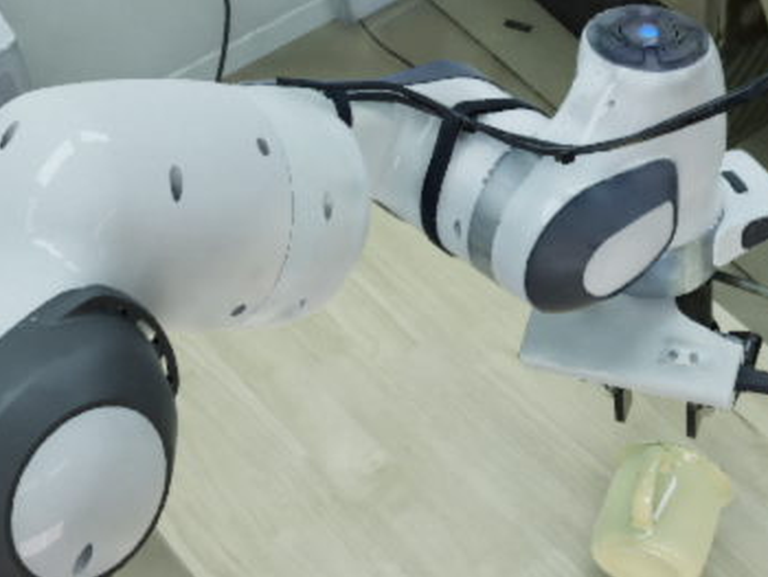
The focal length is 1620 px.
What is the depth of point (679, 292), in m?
1.000
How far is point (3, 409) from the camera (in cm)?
55.1
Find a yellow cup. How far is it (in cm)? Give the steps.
Pixel: (646, 512)
Edge pixels: (603, 502), (714, 533)
Size in the image = √((714 - 603)² + (533 - 502)²) = 115 px
Real size ≈ 8.7 cm
Distance = focal length × real size / size in the image = 1620 × 8.7 / 115 = 122.6 cm
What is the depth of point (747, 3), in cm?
231.3
